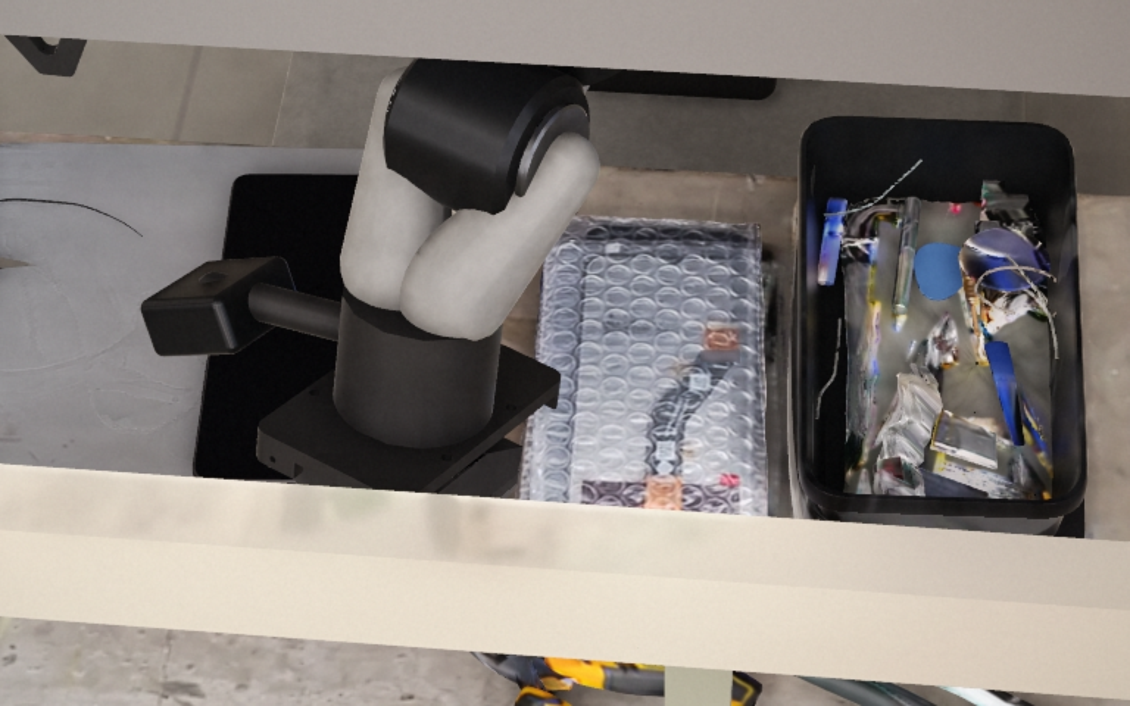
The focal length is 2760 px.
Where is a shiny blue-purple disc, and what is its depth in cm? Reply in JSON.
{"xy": [971, 255], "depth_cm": 114.4}
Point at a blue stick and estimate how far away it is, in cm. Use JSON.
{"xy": [834, 221], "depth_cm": 116.6}
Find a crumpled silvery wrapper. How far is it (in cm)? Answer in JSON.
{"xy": [901, 459], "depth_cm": 107.8}
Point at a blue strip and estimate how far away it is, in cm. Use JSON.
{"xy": [993, 352], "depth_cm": 112.1}
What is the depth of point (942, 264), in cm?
115.3
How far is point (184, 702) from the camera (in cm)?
104.8
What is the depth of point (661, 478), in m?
1.074
